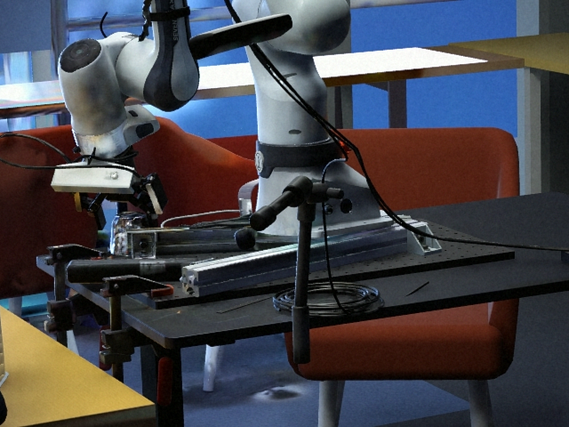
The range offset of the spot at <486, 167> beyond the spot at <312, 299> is 1.8 m.
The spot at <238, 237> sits 2.6 m from the camera.
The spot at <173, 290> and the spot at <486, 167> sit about 1.9 m from each other.
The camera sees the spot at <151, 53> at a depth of 3.1 m.
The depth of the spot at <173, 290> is 3.0 m.
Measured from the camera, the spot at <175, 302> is 2.9 m away.
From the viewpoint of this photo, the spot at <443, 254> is 3.2 m away.
